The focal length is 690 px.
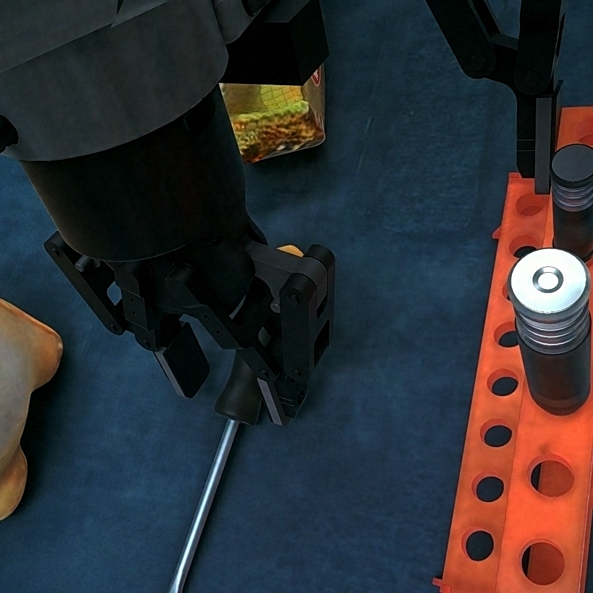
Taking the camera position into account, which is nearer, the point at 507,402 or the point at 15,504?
the point at 507,402

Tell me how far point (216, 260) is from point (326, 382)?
12.0 centimetres

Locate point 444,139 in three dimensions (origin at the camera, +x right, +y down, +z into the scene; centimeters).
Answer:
(8.4, -8.9, 39.1)

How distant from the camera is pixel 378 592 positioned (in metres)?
0.305

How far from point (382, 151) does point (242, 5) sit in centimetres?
17.7

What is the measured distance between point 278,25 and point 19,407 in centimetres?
23.4

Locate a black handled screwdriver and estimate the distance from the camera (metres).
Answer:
(240,392), 0.347 metres

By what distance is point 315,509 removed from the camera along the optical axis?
33.1 cm

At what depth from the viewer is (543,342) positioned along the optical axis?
6.15 inches

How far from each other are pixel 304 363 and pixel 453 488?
0.095 m

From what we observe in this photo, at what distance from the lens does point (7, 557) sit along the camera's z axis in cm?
38.0

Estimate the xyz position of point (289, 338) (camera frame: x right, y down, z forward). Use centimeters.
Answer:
(-0.3, 1.7, 27.3)

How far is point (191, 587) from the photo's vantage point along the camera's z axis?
33.6cm

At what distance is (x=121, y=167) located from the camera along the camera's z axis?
0.217 m

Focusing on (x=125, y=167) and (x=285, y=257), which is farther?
(x=285, y=257)

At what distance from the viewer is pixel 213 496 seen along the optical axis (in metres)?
0.344

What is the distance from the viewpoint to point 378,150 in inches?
15.94

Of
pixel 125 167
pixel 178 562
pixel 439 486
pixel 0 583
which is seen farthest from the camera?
pixel 0 583
